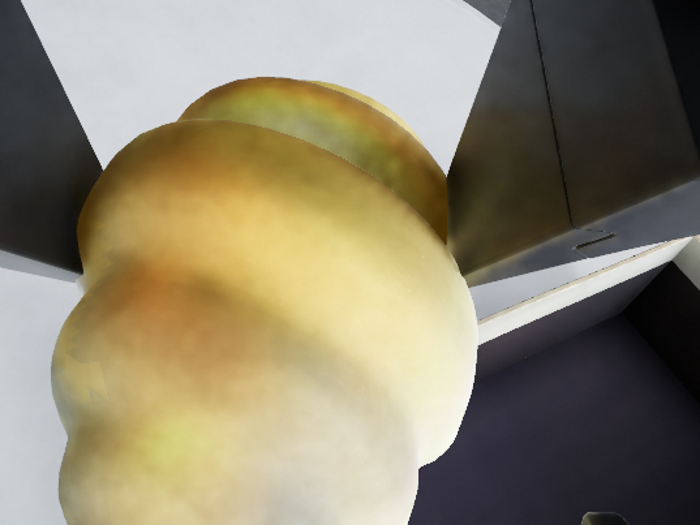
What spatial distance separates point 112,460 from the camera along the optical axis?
0.090m

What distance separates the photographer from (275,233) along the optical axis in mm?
90

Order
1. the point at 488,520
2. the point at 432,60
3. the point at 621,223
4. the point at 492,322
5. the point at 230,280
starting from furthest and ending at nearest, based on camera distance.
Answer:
1. the point at 432,60
2. the point at 488,520
3. the point at 492,322
4. the point at 230,280
5. the point at 621,223

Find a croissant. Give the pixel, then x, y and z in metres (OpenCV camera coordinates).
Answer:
(204,437), at (-0.017, 0.021, 0.089)

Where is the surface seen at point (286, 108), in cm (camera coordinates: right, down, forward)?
(-0.9, -2.2, 10.8)

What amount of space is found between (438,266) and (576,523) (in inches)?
9.33

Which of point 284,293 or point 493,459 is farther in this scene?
point 493,459

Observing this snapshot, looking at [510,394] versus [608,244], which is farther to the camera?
[510,394]

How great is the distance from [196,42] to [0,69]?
357mm

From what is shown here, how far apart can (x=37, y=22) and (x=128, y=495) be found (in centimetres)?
38.5

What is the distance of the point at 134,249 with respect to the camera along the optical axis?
96 millimetres

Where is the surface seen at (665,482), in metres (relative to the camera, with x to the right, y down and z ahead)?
(0.132, 0.092, 0.321)

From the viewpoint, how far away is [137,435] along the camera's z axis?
0.090 metres

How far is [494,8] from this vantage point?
1.910 m

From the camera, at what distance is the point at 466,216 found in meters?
0.107

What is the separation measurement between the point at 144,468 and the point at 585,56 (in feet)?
0.217

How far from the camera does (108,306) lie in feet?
0.301

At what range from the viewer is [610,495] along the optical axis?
31.1 centimetres
